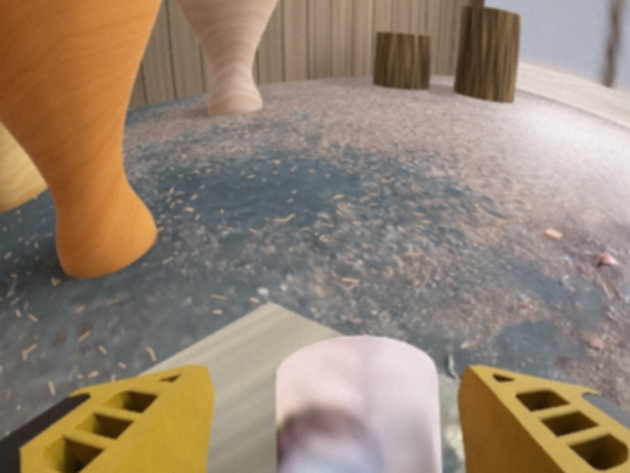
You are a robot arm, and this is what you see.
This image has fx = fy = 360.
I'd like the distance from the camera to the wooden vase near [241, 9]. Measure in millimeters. 1210 mm.
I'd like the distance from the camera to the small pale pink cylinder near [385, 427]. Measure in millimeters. 85 mm.
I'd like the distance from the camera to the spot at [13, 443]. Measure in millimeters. 40 mm.
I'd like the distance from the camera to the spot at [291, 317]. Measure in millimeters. 197 mm.
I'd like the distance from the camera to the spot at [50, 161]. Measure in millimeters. 442 mm.
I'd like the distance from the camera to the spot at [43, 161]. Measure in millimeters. 440 mm.
